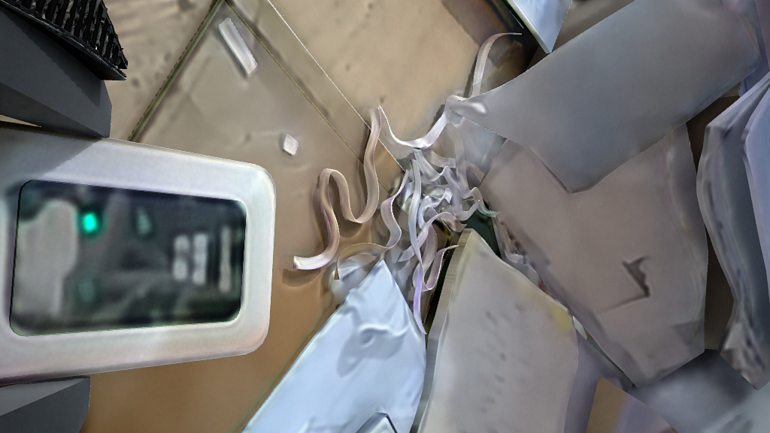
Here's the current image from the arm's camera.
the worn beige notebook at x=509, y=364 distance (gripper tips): 33cm
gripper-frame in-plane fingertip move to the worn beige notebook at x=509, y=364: right by 14cm and down by 7cm
